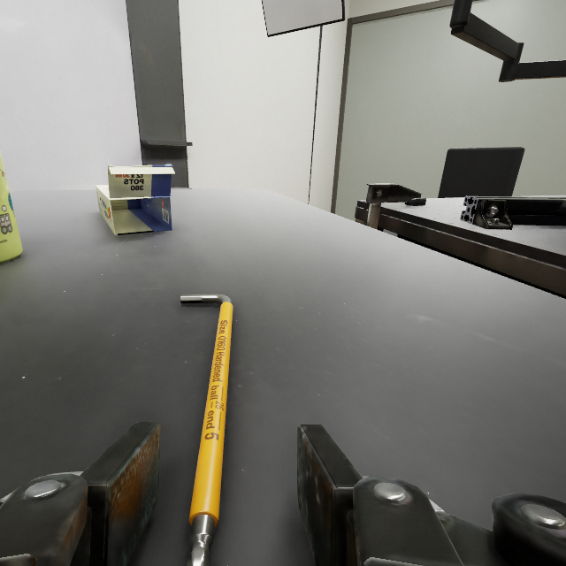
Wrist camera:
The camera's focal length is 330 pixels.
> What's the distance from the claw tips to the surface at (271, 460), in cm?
roughly 2.0 cm
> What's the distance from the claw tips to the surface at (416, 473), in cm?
roughly 5.9 cm
